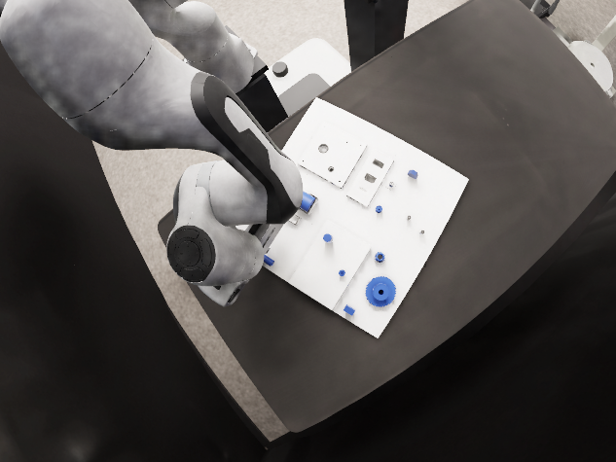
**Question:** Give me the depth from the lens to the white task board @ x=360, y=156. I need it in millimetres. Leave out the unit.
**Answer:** 670

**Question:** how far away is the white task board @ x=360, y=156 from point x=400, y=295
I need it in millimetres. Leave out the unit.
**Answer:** 298

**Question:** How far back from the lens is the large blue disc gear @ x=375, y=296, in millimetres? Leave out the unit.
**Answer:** 628

